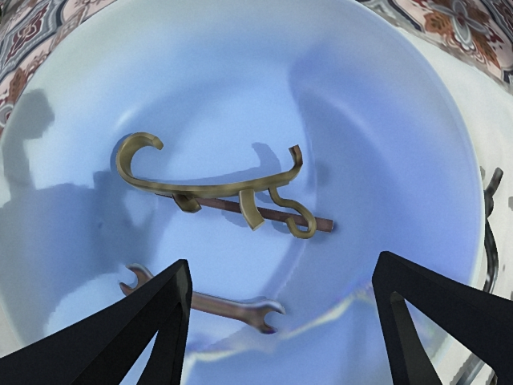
Compute the lateral displacement of the brass hook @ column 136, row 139 from the center of the fingertips. I need it in metres. Leave out the unit. Use signs: + is right.
-0.105
Compute the lateral displacement of the rusty spanner @ column 235, row 311 from the center of the fingertips. I need it in metres. Leave out the unit. Count right as positive.
-0.025
Compute the lateral displacement of the spot at column 30, row 148 from the center of the fingertips. I need it in metres. Leave out the unit. Count right as positive.
-0.172
